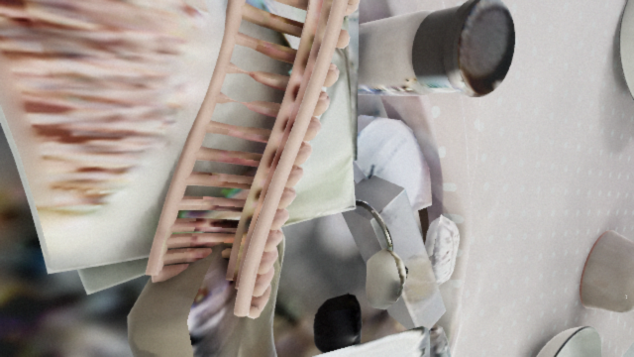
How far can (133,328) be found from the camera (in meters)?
0.129

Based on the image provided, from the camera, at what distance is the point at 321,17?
0.439 ft

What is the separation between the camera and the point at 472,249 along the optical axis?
1.250ft

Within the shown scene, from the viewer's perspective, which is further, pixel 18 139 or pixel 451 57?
pixel 451 57

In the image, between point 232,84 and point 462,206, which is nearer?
point 232,84

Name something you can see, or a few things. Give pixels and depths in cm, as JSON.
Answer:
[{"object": "small grey-white gadget", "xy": [383, 293], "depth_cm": 22.2}]

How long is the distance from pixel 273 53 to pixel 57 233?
9.9 centimetres

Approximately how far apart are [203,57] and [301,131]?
0.148 feet

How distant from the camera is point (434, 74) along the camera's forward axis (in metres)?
0.176

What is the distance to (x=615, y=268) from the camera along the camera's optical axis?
52.7 centimetres

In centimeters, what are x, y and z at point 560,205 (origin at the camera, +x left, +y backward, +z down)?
(-30.2, -47.3, 3.4)

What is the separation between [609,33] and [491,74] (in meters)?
0.413

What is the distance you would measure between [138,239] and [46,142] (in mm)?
45

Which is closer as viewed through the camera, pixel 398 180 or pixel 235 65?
pixel 235 65

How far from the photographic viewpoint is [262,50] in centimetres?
14.5

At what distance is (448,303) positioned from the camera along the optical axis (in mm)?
339

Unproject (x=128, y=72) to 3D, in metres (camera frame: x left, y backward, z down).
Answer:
(0.061, -0.123, -0.034)

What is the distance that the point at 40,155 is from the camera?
120 millimetres
